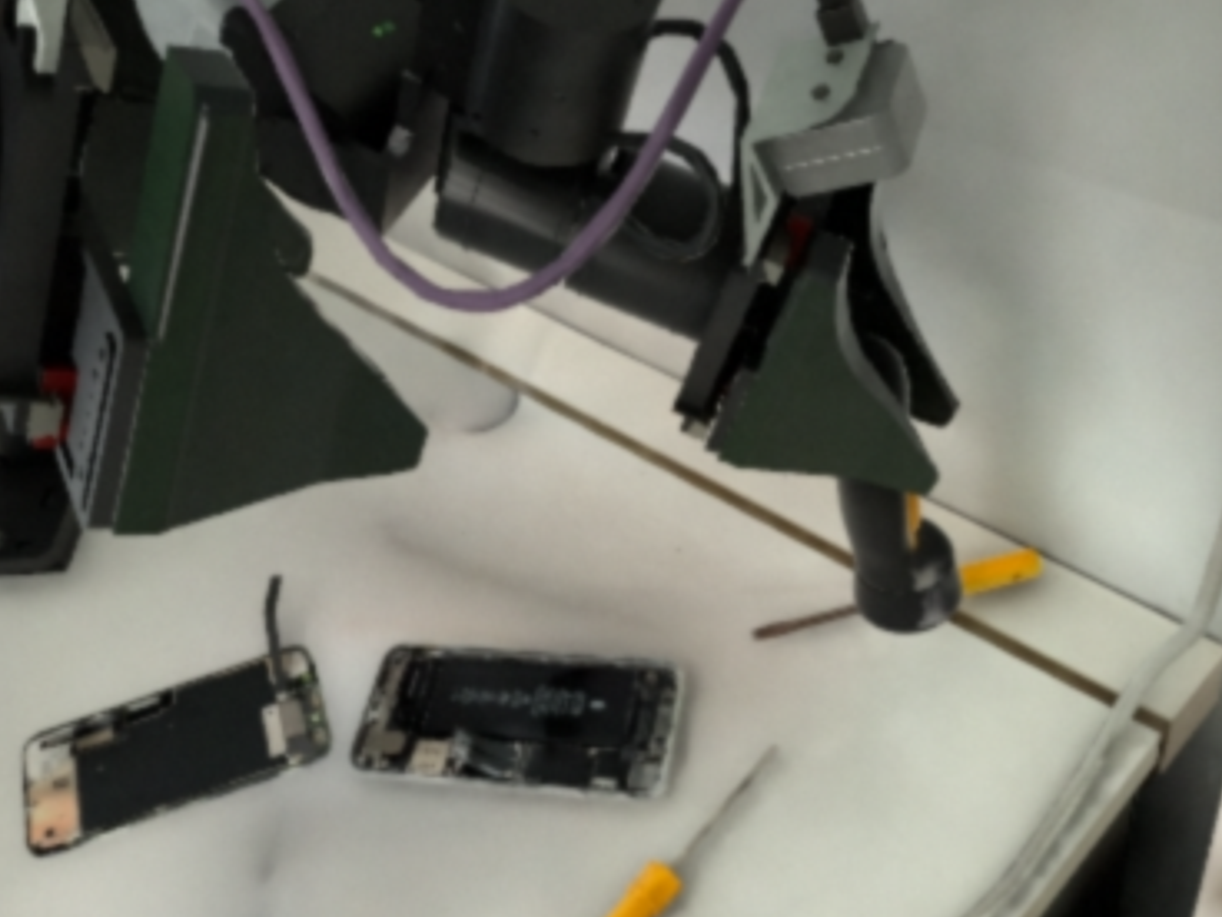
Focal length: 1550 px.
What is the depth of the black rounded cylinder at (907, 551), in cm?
65.8
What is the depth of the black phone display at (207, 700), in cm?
74.5
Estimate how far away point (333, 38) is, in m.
0.546
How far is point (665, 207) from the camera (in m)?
0.536
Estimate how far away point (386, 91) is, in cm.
55.0
